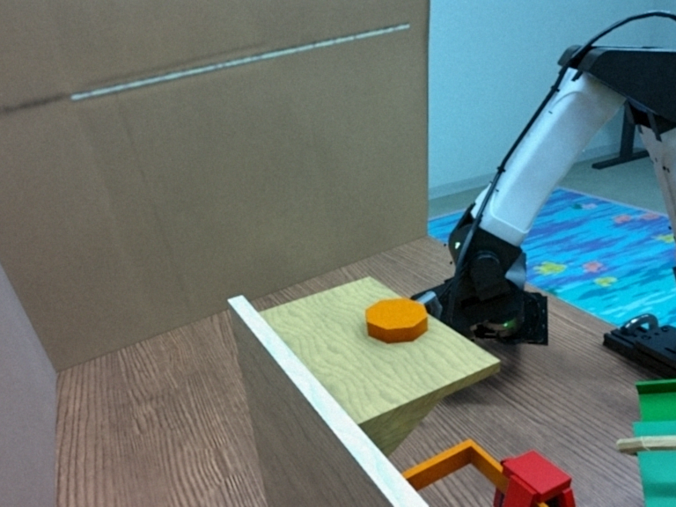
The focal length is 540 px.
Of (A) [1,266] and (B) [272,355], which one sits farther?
(A) [1,266]

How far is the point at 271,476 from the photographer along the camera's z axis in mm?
444

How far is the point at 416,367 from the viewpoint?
0.340 meters

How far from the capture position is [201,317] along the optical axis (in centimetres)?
98.8

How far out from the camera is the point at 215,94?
87.6 centimetres

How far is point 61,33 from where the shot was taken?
72.2 centimetres

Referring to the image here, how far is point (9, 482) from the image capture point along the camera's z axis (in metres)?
0.499

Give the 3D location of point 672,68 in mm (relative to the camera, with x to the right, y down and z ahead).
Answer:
(305, -169, 500)

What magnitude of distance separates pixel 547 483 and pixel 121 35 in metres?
0.777

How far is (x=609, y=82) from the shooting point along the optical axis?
50.7cm

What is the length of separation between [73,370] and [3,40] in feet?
1.626

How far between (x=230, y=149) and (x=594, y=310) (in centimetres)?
189.5

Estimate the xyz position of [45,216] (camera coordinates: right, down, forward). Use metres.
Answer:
(-0.428, -0.054, 0.787)

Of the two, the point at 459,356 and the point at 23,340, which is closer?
the point at 459,356

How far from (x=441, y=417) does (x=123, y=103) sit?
63.2 centimetres

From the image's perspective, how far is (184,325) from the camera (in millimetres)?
973
